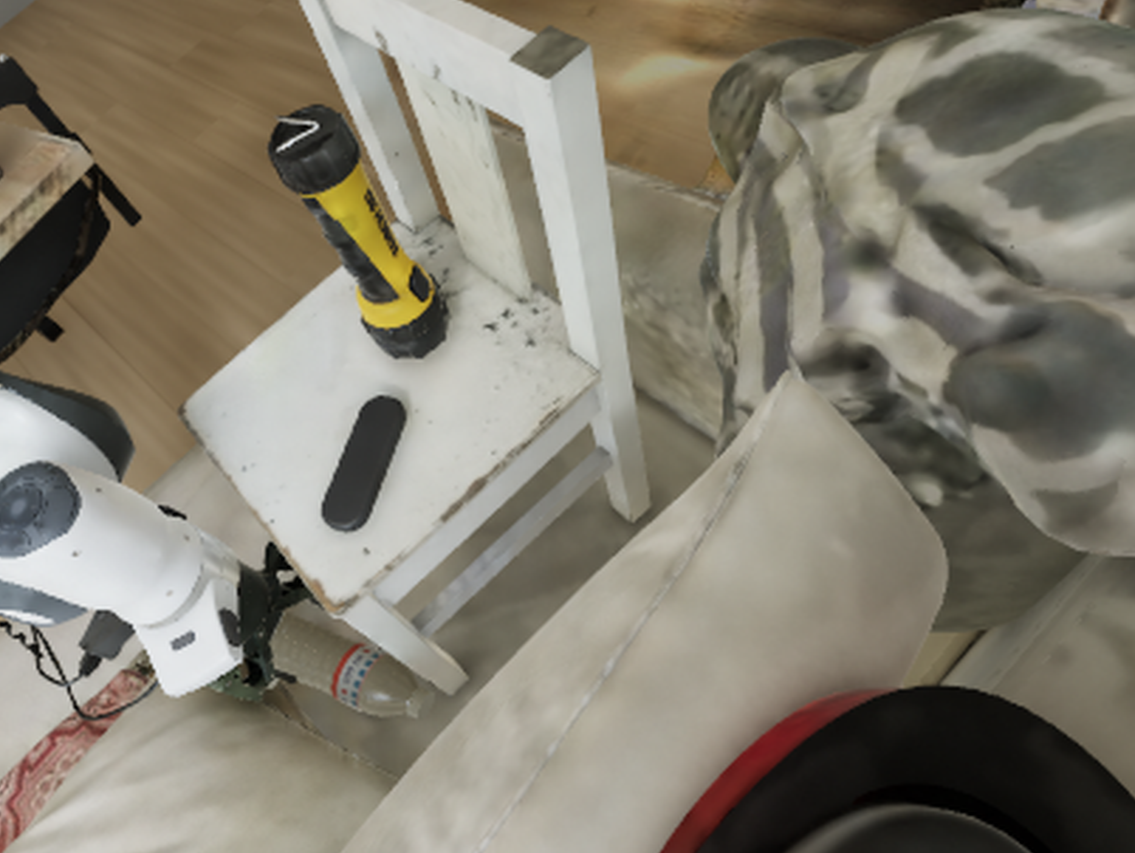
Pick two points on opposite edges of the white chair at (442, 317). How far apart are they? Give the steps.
Real span ≈ 42.1 cm
Endpoints: (375, 641), (504, 20)
Span in the image = √((504 − 375)² + (641 − 20)²) = 634 px
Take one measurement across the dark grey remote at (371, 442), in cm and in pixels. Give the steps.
Real span ≈ 11.5 cm
Endpoints: (337, 530), (391, 395)
Span in the image = √((391 − 337)² + (530 − 395)²) = 145 px
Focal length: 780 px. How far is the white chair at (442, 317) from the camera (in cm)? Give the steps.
Depth = focal length × real span ÷ span in the image = 780 × 42.1 ÷ 634 = 51.8 cm
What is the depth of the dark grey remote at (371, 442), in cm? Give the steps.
Depth = focal length × real span ÷ span in the image = 780 × 11.5 ÷ 145 = 61.9 cm
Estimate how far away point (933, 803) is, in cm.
30.4
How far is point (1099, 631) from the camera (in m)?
0.36
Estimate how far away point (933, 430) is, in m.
0.44
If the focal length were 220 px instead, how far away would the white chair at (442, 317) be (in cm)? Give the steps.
Depth = focal length × real span ÷ span in the image = 220 × 42.1 ÷ 634 = 14.6 cm
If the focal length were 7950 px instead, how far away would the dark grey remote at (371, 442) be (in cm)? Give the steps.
Depth = focal length × real span ÷ span in the image = 7950 × 11.5 ÷ 145 = 630.5 cm
